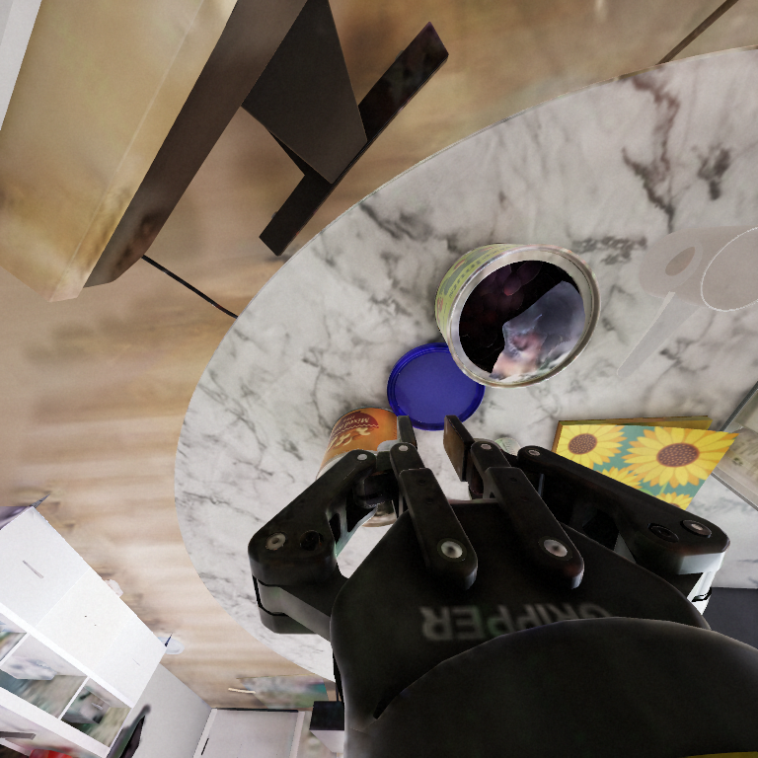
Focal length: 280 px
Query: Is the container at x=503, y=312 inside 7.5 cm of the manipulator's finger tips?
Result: No
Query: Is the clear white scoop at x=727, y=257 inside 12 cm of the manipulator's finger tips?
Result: No
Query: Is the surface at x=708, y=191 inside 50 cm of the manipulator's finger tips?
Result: Yes
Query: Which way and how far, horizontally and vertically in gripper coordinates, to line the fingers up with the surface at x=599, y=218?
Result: Right 12.1 cm, then up 12.9 cm
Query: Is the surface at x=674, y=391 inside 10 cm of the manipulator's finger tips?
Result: No
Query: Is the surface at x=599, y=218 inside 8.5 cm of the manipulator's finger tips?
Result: No
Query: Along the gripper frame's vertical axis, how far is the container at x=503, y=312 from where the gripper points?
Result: Up 6.8 cm
